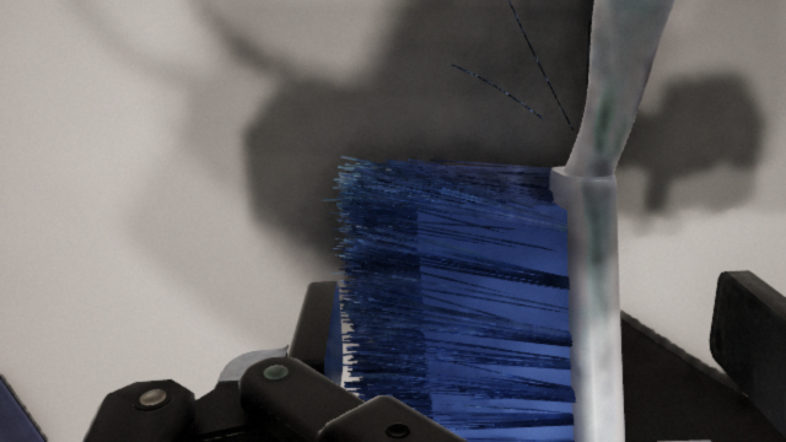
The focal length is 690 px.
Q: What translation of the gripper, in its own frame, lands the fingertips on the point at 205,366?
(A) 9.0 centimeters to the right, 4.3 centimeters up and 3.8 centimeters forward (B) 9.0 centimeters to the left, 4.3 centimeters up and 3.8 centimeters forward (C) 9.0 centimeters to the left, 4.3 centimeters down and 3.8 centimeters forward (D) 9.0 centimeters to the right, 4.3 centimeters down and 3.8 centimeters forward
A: C
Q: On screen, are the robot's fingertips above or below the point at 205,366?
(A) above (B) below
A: A
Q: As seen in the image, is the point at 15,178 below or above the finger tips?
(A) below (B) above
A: B
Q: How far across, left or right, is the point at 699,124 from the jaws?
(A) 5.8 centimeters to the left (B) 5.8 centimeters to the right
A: B
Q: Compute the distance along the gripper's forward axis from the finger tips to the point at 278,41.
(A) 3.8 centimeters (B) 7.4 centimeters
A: A
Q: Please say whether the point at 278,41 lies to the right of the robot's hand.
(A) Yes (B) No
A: B
